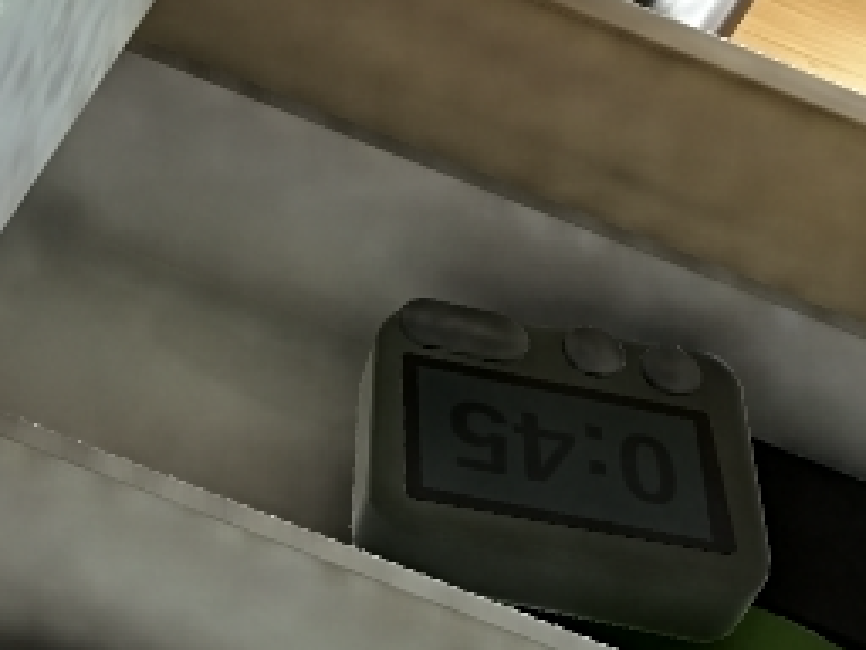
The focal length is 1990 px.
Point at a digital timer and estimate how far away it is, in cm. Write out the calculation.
Pixel: (644, 431)
Edges: (359, 426), (760, 508)
Apparent size = sqrt((760 - 359)^2 + (508 - 426)^2) = 409 px
Real size ≈ 7.2 cm
Distance = focal length * real size / apparent size = 1990 * 7.2 / 409 = 35.0 cm
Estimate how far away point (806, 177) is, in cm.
35.6
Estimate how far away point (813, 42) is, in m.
1.798
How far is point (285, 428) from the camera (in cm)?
38.3
